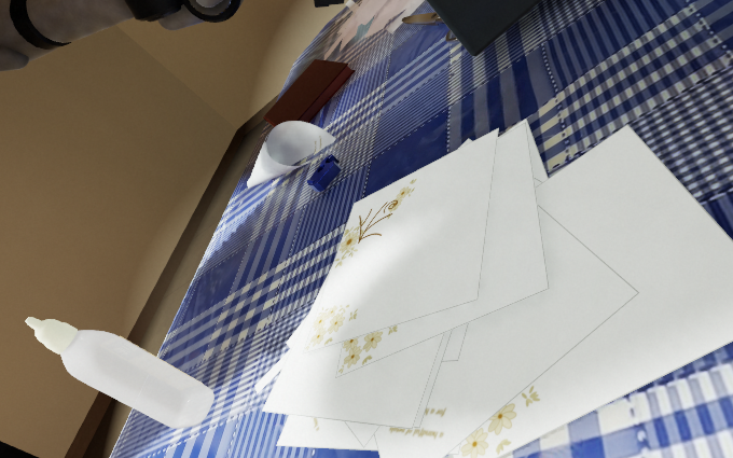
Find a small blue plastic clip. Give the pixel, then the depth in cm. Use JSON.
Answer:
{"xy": [330, 166], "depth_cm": 46.1}

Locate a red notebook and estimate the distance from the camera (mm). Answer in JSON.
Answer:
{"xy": [302, 105], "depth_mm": 642}

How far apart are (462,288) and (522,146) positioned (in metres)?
0.088

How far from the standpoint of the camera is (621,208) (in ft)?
0.725

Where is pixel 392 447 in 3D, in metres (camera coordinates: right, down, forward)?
(0.011, 0.089, 0.229)

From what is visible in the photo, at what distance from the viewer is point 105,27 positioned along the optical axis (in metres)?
0.589

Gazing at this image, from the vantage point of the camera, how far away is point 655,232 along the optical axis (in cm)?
20.2

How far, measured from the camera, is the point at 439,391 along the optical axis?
23.0 cm

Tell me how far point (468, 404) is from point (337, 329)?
4.14 inches

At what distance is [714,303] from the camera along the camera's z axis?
0.170 m

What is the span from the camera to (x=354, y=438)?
0.250 meters

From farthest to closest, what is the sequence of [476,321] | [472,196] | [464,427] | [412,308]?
1. [472,196]
2. [412,308]
3. [476,321]
4. [464,427]

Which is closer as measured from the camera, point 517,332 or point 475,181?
point 517,332

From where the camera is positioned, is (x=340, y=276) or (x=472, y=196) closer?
(x=472, y=196)

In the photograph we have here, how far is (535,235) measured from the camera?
24.1cm

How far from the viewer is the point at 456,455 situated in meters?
0.205

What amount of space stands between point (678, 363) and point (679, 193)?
0.070m

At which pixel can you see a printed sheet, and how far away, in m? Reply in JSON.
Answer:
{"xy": [344, 400], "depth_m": 0.267}

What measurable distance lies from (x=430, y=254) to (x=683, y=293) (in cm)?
12.7

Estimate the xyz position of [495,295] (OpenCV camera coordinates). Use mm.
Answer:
(54, 28, 235)
